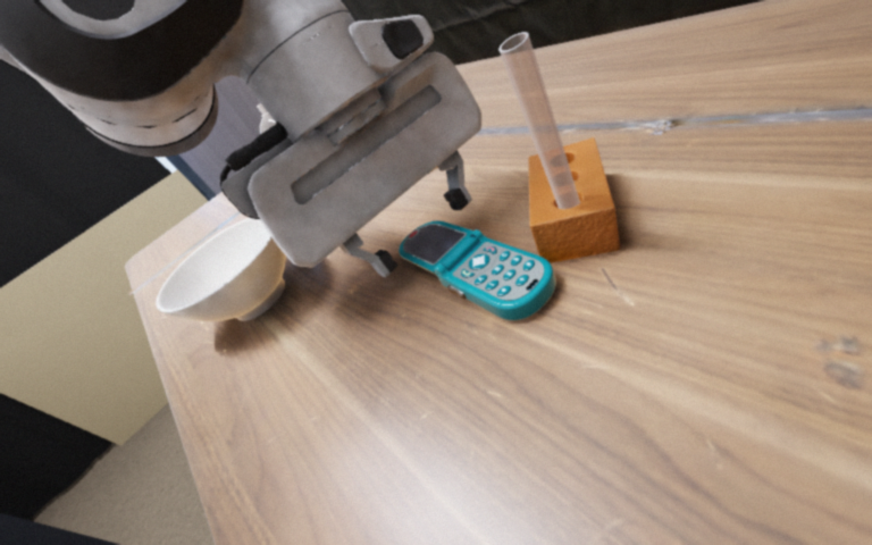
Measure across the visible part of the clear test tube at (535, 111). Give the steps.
Actual size ≈ 11.1 cm
Endpoints: (512, 36), (565, 208)
Apparent size = √((565 − 512)² + (208 − 36)²) = 180 px
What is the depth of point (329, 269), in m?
0.408
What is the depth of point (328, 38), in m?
0.232
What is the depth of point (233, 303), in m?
0.350
